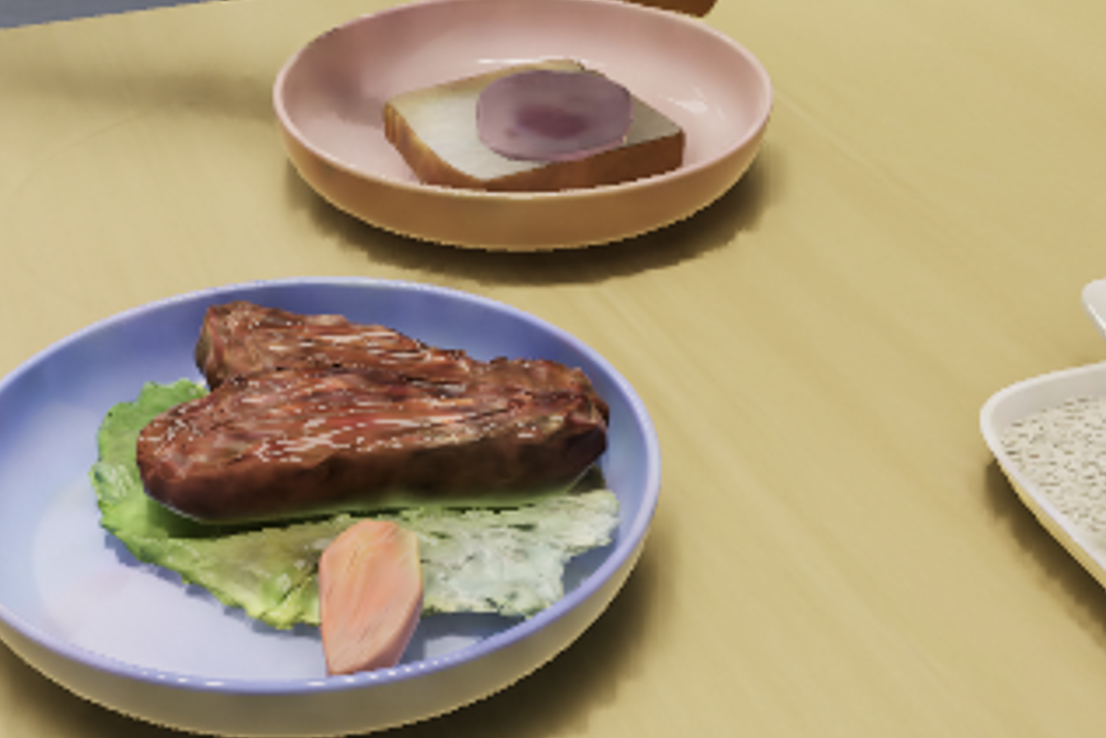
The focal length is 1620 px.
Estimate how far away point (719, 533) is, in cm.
49.8
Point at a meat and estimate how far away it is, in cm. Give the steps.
Pixel: (355, 442)
Opposite edges: (136, 454), (604, 424)
Apparent size = √((604 − 136)² + (454 − 424)²) = 469 px
True size ≈ 13.9 cm
Distance = focal length × true size / apparent size = 1620 × 13.9 / 469 = 48.0 cm
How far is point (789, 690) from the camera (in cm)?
44.3
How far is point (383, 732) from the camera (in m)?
0.44
